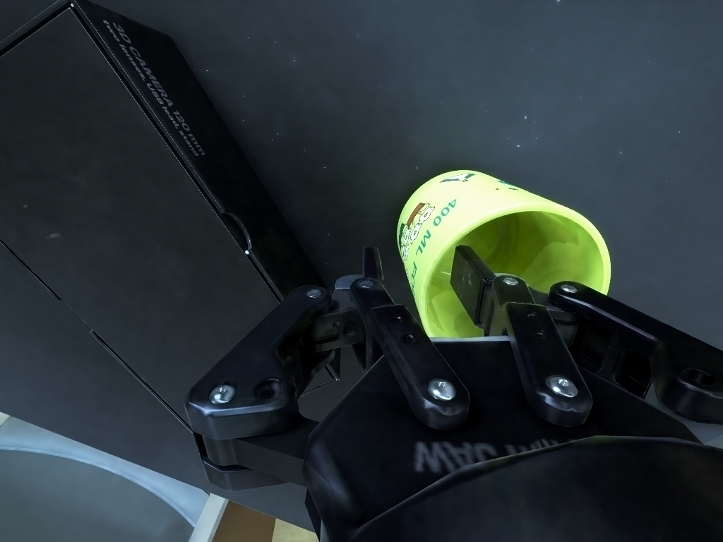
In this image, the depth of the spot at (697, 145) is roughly 0.22 metres.
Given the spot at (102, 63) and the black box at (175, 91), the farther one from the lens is the black box at (175, 91).
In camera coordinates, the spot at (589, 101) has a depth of 0.21 metres.
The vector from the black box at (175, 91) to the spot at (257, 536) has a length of 1.60 metres.
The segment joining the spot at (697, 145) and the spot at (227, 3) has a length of 0.30 metres.
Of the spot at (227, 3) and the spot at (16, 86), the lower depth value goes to the spot at (16, 86).
